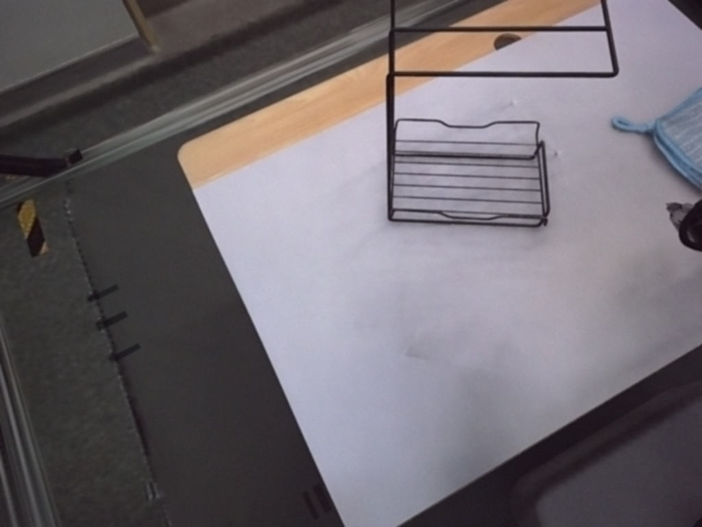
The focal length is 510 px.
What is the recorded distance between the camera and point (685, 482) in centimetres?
86.1

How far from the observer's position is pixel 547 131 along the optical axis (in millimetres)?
718

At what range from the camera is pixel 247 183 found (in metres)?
0.71

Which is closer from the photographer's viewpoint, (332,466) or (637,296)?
(332,466)

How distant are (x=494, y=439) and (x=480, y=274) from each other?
198mm

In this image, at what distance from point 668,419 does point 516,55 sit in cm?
68.5

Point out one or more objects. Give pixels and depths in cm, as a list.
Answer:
- black wire rack [607, 75]: 42.0 cm

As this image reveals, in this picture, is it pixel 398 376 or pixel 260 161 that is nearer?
pixel 398 376

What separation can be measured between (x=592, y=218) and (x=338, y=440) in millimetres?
429

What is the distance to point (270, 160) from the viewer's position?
28.34 inches

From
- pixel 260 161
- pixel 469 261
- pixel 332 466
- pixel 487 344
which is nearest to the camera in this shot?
pixel 332 466

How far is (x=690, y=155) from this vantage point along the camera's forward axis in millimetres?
666

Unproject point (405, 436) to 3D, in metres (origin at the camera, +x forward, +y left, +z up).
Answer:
(0.566, -0.061, -0.193)

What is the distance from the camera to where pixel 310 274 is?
649mm

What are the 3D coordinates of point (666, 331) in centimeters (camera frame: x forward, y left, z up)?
(59.9, -37.3, -8.1)

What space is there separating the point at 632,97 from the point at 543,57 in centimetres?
14.1

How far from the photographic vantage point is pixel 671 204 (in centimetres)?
54.8

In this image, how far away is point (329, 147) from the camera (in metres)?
0.72
